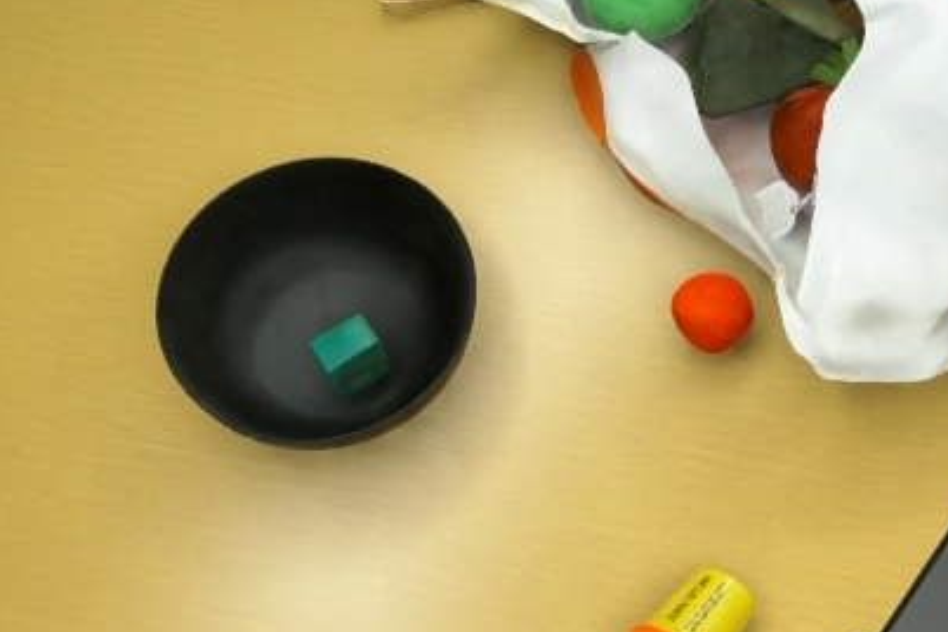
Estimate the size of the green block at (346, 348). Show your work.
Actual size ~ 3.8 cm
Opposite edges: (334, 327), (367, 385)
Size in pixels = sqrt((367 - 334)**2 + (385 - 327)**2) = 67 px
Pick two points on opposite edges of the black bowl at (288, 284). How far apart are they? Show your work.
Actual size ~ 17.1 cm
Opposite edges: (156, 303), (476, 303)
Size in pixels = 476 - 156 = 320 px
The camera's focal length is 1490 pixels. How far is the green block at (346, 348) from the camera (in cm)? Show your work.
Distance from the camera = focal length * actual size / size in pixels = 1490 * 3.8 / 67 = 84.5 cm
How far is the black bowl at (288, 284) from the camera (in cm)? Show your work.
Distance from the camera = focal length * actual size / size in pixels = 1490 * 17.1 / 320 = 79.6 cm
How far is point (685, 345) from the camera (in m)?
0.86
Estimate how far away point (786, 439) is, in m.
0.84
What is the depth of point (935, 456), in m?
0.83
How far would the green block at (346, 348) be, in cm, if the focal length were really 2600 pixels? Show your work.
Distance from the camera = focal length * actual size / size in pixels = 2600 * 3.8 / 67 = 147.5 cm
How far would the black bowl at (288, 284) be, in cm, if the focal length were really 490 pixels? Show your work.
Distance from the camera = focal length * actual size / size in pixels = 490 * 17.1 / 320 = 26.2 cm
